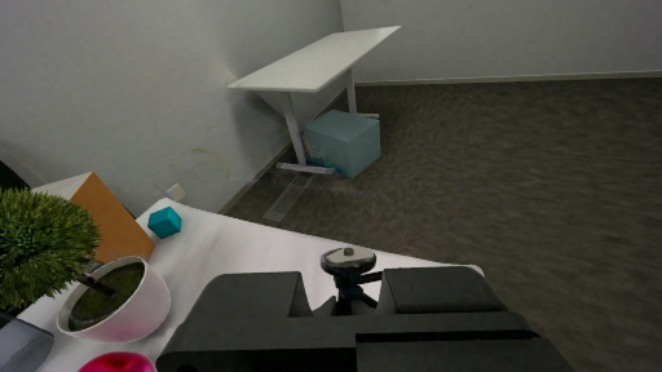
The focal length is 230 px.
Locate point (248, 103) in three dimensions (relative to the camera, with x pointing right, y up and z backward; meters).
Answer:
(-0.577, 0.577, -1.648)

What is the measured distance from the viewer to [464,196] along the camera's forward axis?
4.415 feet

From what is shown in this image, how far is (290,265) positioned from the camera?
0.37m

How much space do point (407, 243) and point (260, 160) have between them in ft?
4.08

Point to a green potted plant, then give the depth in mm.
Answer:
[129, 301], 278 mm

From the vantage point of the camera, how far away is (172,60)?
3.858 feet

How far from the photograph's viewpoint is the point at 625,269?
924mm

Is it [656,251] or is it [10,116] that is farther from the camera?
[656,251]

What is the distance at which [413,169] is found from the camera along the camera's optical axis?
63.28 inches

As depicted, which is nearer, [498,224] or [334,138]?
[498,224]

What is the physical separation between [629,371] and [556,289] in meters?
0.26

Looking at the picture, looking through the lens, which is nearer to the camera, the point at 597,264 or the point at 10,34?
the point at 10,34

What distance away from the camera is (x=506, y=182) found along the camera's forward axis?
1.37 meters

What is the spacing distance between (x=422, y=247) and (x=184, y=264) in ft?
3.40

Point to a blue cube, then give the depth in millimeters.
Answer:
(158, 222), 450 millimeters

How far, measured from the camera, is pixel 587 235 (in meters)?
1.05

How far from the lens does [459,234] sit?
3.839ft

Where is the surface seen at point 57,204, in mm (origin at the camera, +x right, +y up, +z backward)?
(-272, -19, -233)

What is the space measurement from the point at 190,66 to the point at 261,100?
54.6 centimetres
